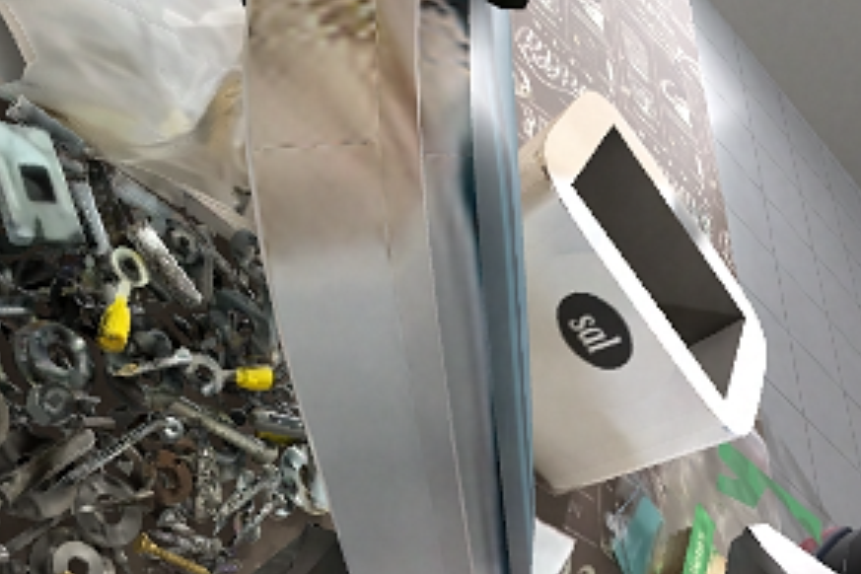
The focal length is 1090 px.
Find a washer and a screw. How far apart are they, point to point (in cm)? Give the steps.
Washer: at (36, 341), depth: about 29.7 cm
Screw: at (10, 566), depth: about 27.7 cm
Gap in the image plane: about 5.9 cm
Depth gap = 29.7 - 27.7 = 2.0 cm
Total distance = sqrt(gap in the image plane^2 + depth gap^2) = sqrt(5.9^2 + 2.0^2) = 6.2 cm
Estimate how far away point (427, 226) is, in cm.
11.1
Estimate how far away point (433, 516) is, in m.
0.133
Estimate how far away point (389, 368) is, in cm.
11.4
